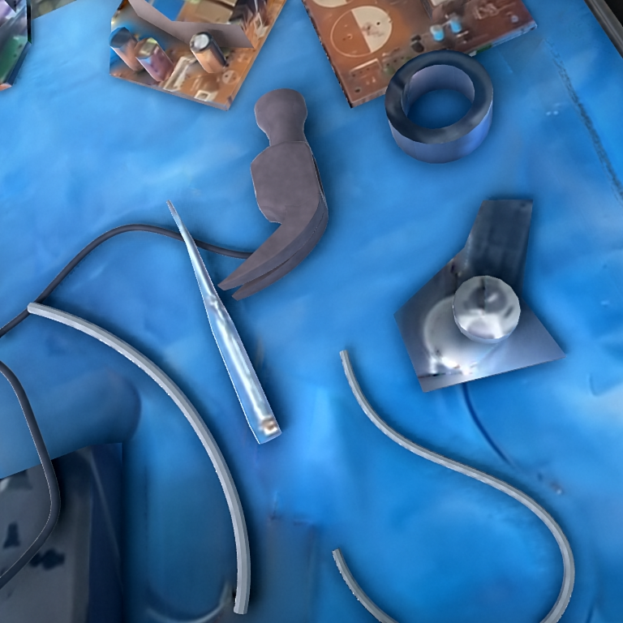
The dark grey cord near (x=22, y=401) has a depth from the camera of 249 millimetres.
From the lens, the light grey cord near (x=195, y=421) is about 256 millimetres away.
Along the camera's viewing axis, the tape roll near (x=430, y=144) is 250 millimetres out.
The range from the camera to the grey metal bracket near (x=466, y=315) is 229 millimetres.
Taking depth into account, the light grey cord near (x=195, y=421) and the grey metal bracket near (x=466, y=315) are 134 millimetres apart.
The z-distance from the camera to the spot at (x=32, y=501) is 241 millimetres.
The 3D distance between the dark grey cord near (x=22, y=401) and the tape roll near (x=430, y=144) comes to 224 millimetres.
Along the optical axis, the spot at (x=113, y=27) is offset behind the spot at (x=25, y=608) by 105 millimetres.
